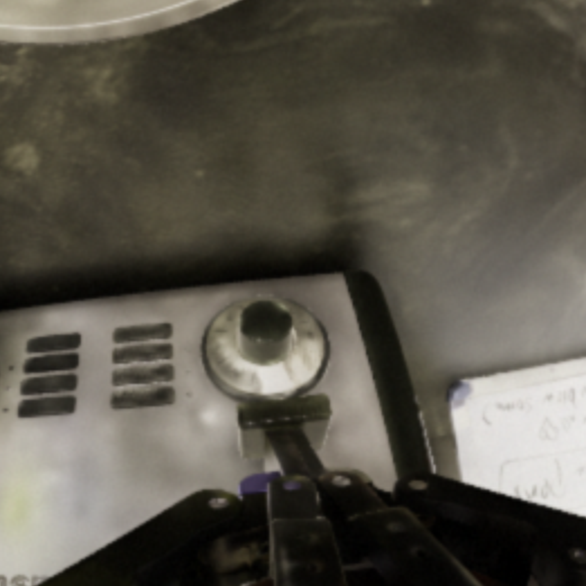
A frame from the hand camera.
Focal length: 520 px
What is the distance between the camera and the surface at (194, 297) in mm? Leave out the unit.
223
depth check: the surface at (414, 360) vs the surface at (187, 108), which is farther
surface at (414, 360)
How long would a straight line from the surface at (562, 108) to the surface at (209, 463) be in mm? Leave out the unit.
202
The surface at (209, 463): more than 80 millimeters from the lens or not? Return a boolean.
True
how much further back is the surface at (373, 19) compared to the surface at (486, 539)
In mm, please. Leave out the unit.
53
